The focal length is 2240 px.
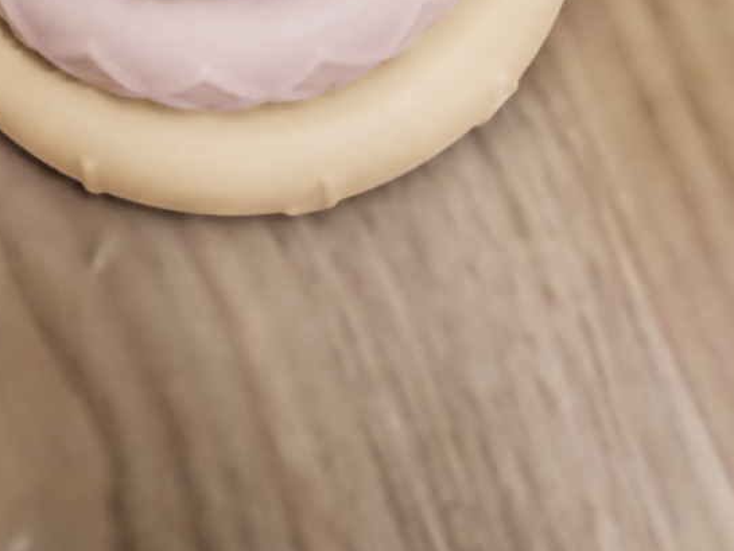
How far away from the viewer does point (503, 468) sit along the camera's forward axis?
28.8 cm

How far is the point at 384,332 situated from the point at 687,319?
4.0cm

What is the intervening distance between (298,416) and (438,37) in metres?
0.052

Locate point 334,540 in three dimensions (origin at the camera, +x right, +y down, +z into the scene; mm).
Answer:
(-4, 34, 286)

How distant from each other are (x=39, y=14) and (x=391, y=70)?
0.045 metres

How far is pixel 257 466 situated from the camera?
288mm

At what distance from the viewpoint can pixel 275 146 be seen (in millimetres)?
283

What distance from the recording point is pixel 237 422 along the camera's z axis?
29.0 cm

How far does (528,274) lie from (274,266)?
3.4cm

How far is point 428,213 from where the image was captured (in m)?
0.298

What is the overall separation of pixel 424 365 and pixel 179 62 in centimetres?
5.3

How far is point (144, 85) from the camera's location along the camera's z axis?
0.273m

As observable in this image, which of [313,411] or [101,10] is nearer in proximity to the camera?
[101,10]

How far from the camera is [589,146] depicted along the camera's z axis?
0.300 metres

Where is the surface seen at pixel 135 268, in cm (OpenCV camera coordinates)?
(-3.1, -0.1, 29.6)

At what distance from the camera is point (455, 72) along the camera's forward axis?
11.23 inches

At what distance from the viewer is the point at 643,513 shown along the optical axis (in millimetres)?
286

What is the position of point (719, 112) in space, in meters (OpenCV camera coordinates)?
(0.047, -0.022, 0.301)
